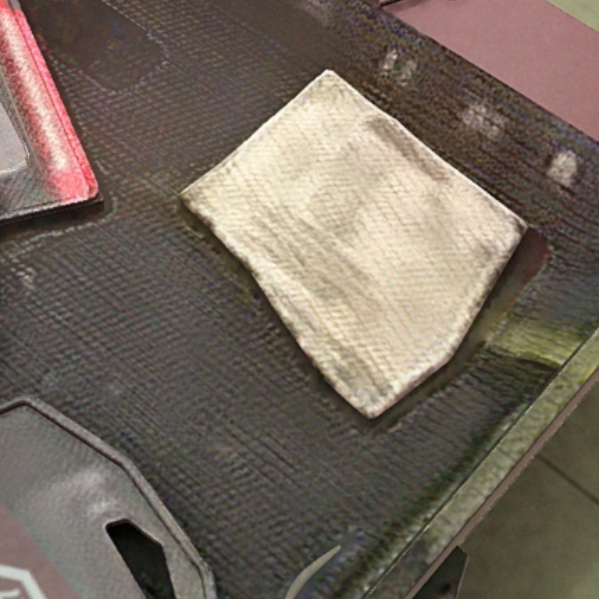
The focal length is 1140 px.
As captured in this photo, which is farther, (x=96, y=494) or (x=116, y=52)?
(x=116, y=52)

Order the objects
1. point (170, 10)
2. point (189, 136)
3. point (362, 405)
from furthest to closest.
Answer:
1. point (170, 10)
2. point (189, 136)
3. point (362, 405)

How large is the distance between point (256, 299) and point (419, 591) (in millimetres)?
94

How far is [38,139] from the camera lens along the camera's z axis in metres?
0.347

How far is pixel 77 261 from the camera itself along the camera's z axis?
1.072ft

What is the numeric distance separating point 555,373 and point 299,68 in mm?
133

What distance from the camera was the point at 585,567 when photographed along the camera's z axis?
1096mm

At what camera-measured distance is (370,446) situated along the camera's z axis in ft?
0.978

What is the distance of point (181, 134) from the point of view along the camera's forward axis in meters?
0.354

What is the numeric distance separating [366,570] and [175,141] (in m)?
0.150

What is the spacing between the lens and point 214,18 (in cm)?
37.8

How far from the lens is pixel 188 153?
350mm

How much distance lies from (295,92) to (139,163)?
5.6 centimetres

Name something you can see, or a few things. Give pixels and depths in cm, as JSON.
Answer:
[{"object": "off-white flat sheet", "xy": [332, 239], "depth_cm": 33.0}]

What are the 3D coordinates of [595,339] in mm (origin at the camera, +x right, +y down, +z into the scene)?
(79, 11, 303)

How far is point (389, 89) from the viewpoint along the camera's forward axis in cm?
35.8

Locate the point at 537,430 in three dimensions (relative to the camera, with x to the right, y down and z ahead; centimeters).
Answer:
(6.0, 3.3, 28.7)

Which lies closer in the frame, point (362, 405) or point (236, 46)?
point (362, 405)
